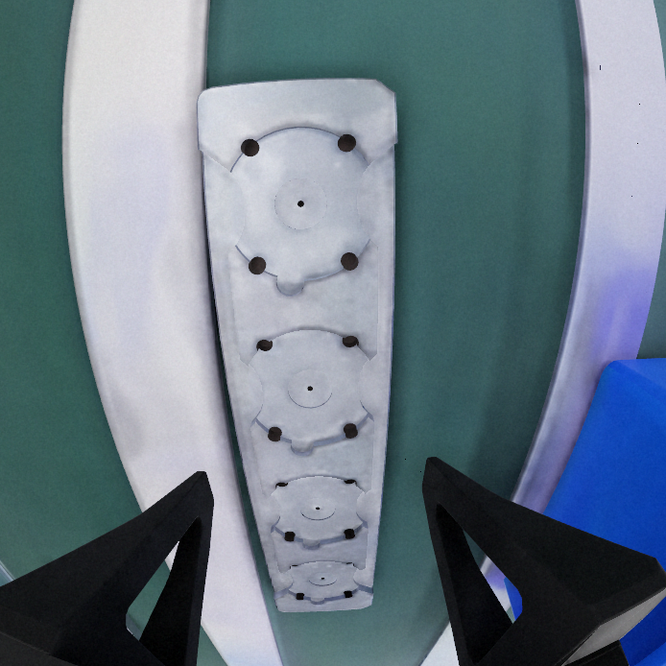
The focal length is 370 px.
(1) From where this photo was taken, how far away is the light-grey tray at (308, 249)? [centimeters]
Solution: 8.9 cm.
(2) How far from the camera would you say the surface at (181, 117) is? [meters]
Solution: 0.081 m.
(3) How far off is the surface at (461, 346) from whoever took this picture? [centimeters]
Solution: 11.4 cm.
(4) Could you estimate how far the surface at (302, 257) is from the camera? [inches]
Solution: 3.5 in.
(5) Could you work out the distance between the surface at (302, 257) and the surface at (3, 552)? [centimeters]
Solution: 29.2 cm.
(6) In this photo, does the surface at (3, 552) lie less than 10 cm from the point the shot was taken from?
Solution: No.
